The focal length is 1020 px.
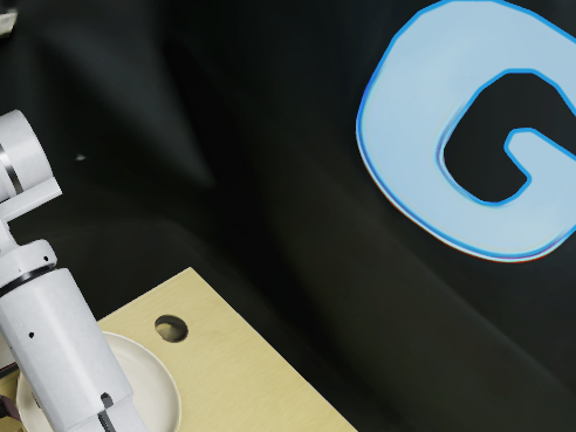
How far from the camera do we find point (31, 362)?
0.801 m

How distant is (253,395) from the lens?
1.416 metres

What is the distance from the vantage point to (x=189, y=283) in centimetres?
151.0

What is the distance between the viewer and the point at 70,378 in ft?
2.610

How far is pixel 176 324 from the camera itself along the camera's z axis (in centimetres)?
146.8

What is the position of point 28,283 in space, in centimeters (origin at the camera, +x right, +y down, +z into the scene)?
(-20.7, 5.4, 80.3)

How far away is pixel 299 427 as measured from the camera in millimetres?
1407

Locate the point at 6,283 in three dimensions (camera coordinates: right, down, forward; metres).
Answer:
(-0.226, 0.055, 0.807)

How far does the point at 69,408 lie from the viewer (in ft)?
2.607

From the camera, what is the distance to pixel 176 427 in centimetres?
129.4

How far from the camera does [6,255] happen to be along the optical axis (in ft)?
2.644
